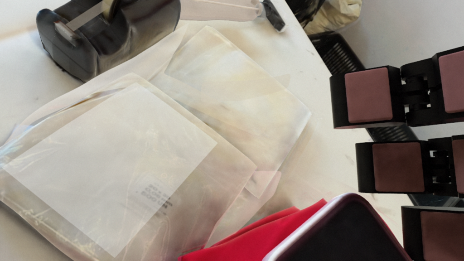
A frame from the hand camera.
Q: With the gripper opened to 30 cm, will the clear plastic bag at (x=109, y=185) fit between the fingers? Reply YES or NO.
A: YES
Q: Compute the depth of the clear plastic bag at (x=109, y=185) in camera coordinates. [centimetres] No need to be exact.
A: about 29 cm
